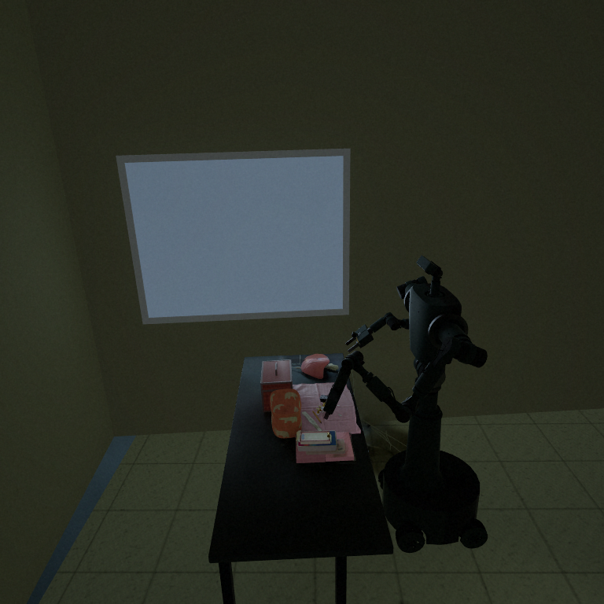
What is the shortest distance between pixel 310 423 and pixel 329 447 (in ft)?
0.849

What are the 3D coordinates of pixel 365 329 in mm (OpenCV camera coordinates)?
(354, 156, 2571)

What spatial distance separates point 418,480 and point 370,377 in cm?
83.4

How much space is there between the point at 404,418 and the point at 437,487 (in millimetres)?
785

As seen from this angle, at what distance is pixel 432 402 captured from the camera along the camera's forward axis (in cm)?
221.5

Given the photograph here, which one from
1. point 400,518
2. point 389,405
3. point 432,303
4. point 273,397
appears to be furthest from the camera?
point 400,518

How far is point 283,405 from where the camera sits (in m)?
2.203

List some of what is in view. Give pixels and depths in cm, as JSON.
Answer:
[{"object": "pink nail lamp", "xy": [313, 366], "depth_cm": 251.4}, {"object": "red case", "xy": [275, 370], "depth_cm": 223.6}, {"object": "orange bear bag", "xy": [288, 406], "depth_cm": 221.0}]

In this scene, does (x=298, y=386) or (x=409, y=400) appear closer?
(x=409, y=400)

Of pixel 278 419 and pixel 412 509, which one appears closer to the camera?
pixel 278 419

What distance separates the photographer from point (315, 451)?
1895 millimetres

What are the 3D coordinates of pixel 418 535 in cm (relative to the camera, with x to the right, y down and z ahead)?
(57.4, 114.9, 225.9)

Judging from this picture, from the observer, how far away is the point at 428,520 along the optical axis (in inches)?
88.16

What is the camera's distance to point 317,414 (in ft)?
7.191

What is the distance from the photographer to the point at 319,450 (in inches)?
74.56

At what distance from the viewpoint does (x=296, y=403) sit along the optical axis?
2.160m

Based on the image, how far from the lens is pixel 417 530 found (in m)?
2.267

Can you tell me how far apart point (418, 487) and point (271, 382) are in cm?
93.8
